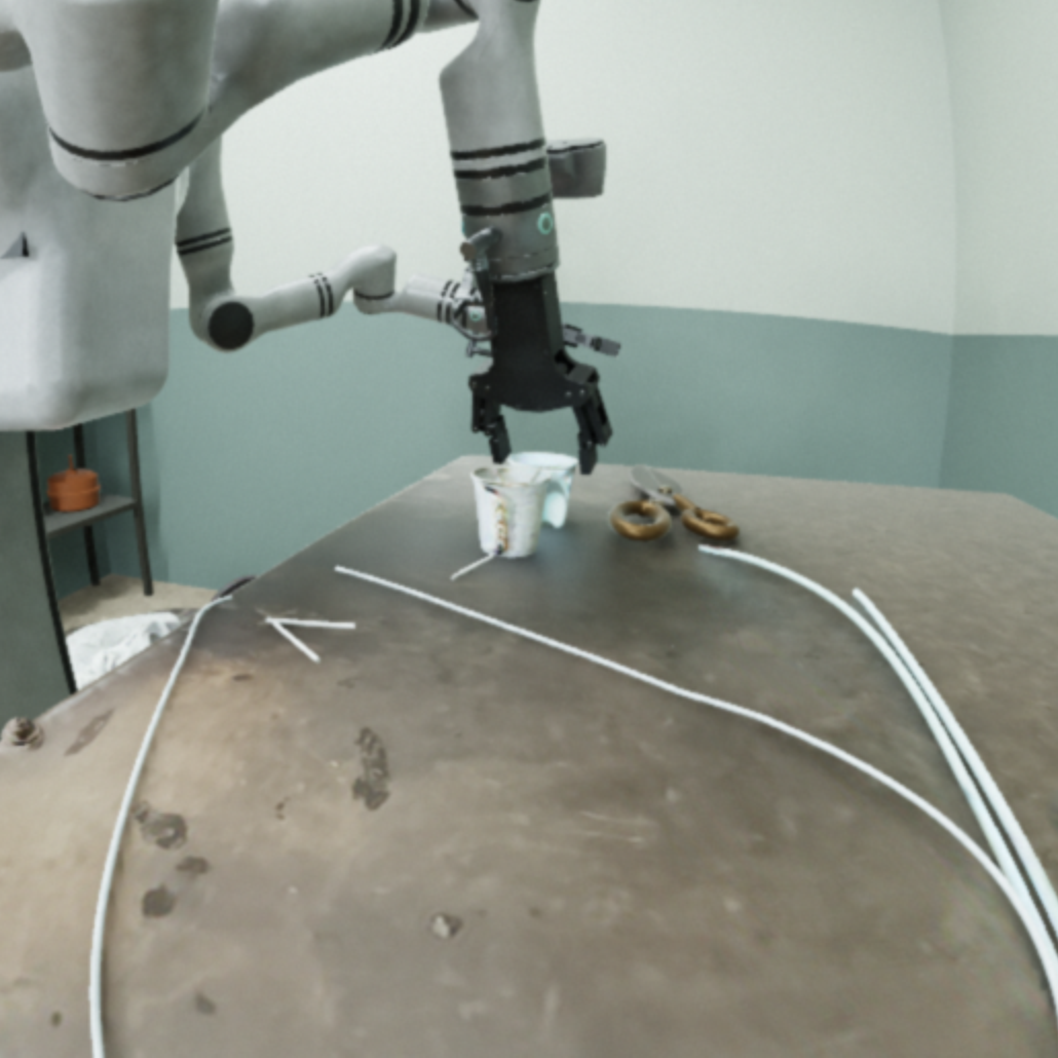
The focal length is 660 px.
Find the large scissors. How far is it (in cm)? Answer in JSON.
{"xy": [691, 520], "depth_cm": 46.4}
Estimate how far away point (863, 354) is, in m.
1.785
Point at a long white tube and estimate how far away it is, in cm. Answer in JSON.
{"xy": [952, 754], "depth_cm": 18.5}
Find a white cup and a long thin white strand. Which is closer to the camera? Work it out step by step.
White cup: at (508, 531), depth ~ 40.5 cm
Long thin white strand: at (952, 828), depth ~ 14.3 cm
Compare the depths: 14.3 < 40.5
Closer: long thin white strand
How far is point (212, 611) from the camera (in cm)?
30.3
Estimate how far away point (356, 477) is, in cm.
216.5
